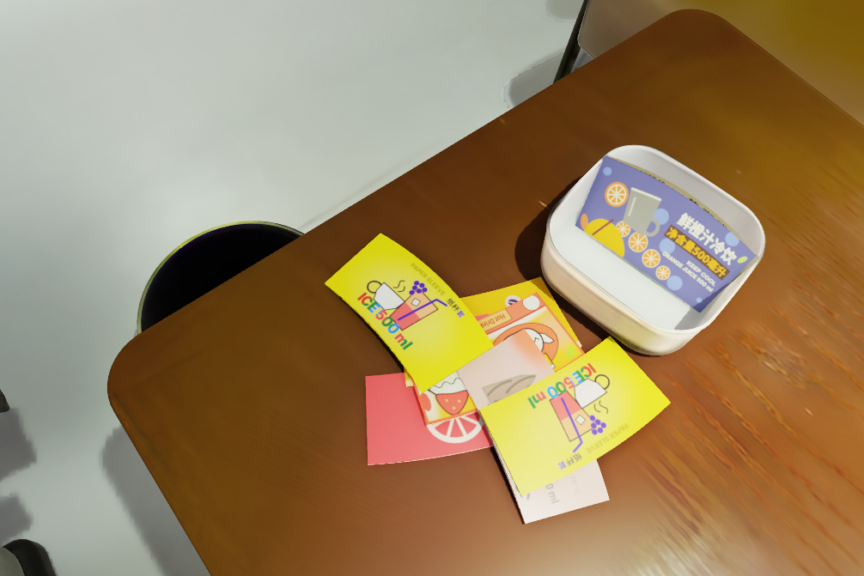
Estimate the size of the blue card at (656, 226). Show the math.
Real span ≈ 11.5 cm
Edge pixels: (593, 182), (732, 279)
Span in the image = √((732 − 593)² + (279 − 182)²) = 169 px
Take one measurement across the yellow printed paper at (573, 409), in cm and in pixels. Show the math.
Real span ≈ 5.9 cm
Edge pixels: (553, 373), (599, 456)
Span in the image = √((599 − 553)² + (456 − 373)²) = 95 px
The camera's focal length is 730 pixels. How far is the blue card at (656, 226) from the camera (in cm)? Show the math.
Depth = focal length × real span / span in the image = 730 × 11.5 / 169 = 49.7 cm
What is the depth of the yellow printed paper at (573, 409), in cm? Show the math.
Depth = focal length × real span / span in the image = 730 × 5.9 / 95 = 45.3 cm
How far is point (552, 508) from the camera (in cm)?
44.8
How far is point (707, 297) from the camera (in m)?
0.509
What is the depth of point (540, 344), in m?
0.498
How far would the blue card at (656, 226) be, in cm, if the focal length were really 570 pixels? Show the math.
Depth = focal length × real span / span in the image = 570 × 11.5 / 169 = 38.8 cm
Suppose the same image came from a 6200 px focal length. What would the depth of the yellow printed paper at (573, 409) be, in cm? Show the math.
Depth = focal length × real span / span in the image = 6200 × 5.9 / 95 = 385.1 cm
